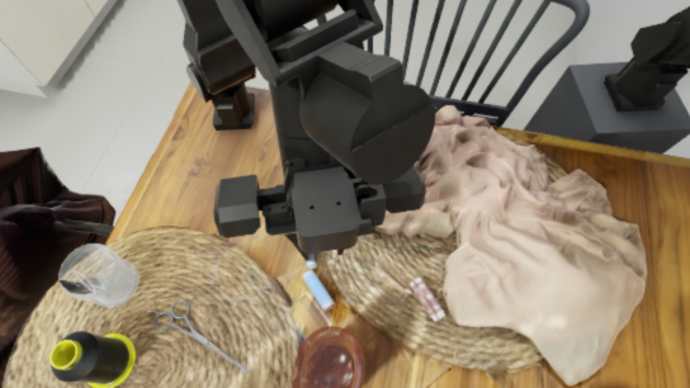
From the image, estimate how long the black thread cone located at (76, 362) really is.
3.6 in
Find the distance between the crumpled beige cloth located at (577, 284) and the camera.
15.4 in
